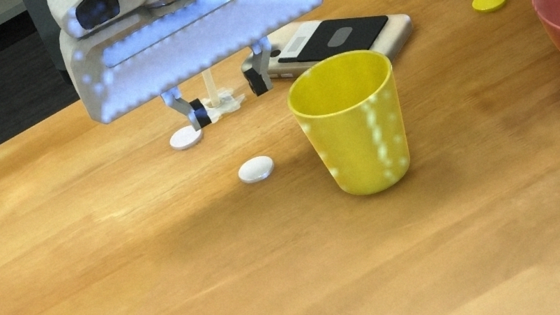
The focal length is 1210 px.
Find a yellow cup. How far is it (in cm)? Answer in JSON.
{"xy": [342, 119], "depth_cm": 82.6}
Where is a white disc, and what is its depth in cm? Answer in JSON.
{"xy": [263, 166], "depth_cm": 95.9}
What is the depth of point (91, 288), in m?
0.94
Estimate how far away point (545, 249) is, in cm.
76.7
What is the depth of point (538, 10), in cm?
86.1
